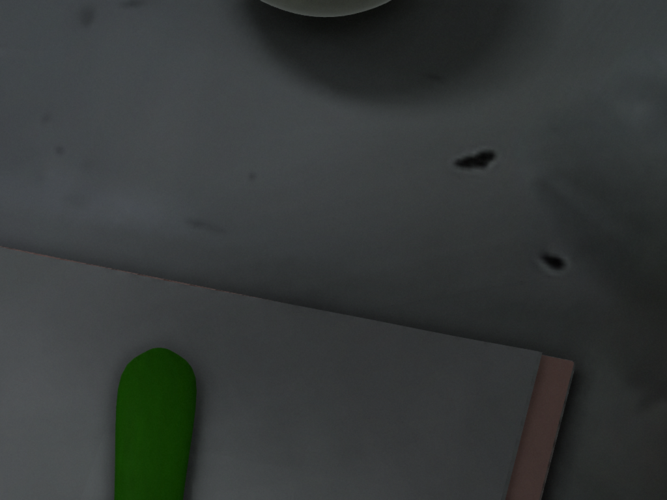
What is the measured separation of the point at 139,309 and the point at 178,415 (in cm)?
5.2

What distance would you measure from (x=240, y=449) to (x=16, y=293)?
0.335 ft

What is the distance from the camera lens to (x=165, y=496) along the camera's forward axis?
85.2cm

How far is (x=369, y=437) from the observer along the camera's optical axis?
2.873ft

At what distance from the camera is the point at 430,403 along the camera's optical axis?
884mm

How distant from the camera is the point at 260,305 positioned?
90.8 cm

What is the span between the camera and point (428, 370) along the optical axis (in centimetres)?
89.2

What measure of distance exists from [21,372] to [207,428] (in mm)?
68

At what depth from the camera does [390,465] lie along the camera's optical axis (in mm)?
869

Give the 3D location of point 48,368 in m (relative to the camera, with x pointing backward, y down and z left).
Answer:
(-0.891, 0.041, 0.098)

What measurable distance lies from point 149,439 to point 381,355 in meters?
0.088

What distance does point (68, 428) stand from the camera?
2.878ft

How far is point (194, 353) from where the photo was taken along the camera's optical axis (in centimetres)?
89.6

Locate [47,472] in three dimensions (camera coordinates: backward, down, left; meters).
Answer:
(-0.867, 0.074, 0.095)
